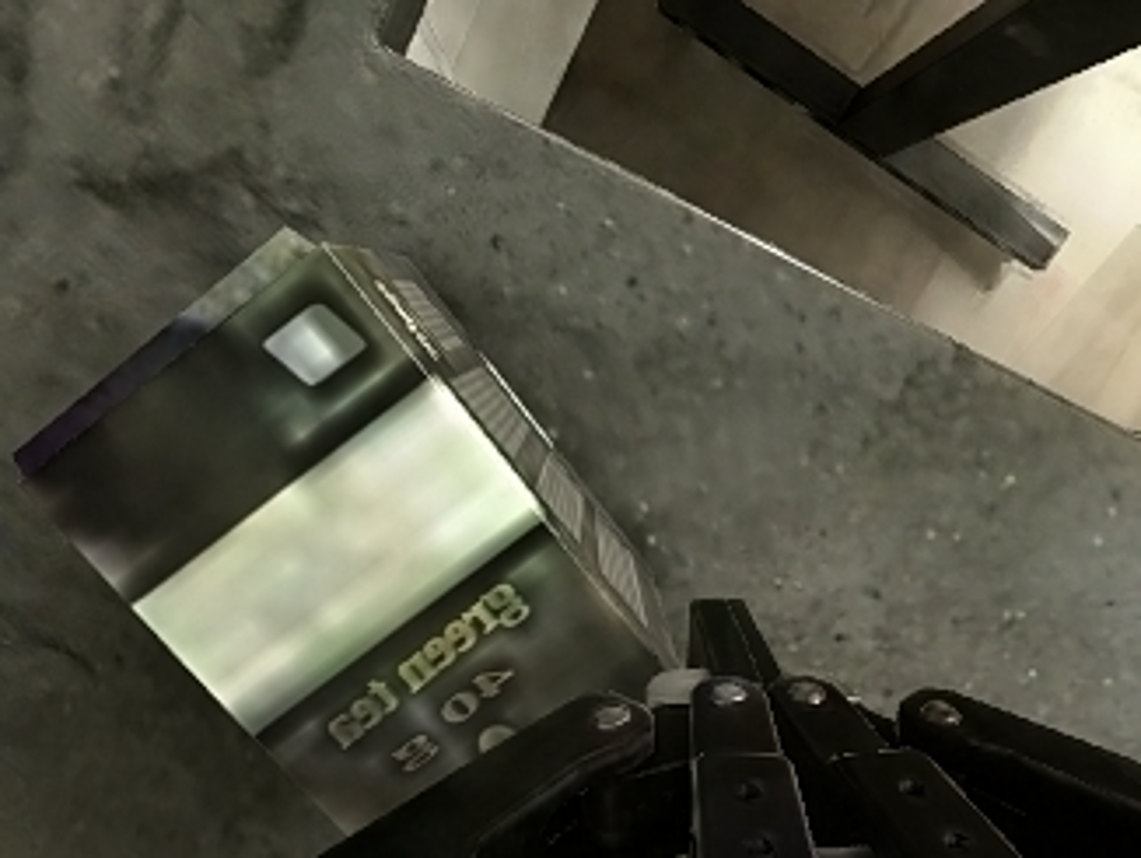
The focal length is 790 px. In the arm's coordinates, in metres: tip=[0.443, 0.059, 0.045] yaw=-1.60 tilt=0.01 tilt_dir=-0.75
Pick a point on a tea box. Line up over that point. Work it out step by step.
Tea box: pixel (351, 397)
Spot straight below the gripper: (661, 507)
Error right in the picture ≈ -0.077 m
Error up in the picture ≈ 0.050 m
Picture right, in the arm's axes = (cos(yaw), sin(yaw)) = (cos(-1.60), sin(-1.60)) = (-0.029, -1.000)
Picture up, in the arm's axes = (-sin(yaw), cos(yaw)) = (1.000, -0.029)
Move = error right × picture right + error up × picture up = -0.077 × (-0.029, -1.000) + 0.050 × (1.000, -0.029) = (0.052, 0.076) m
Target = tip + move = (0.443, 0.059) + (0.052, 0.076) = (0.495, 0.135) m
Length of the move = √(0.052² + 0.076²) = 0.092 m
Lined up already (within 0.02 m)? 0.092 ≥ 0.02, so no
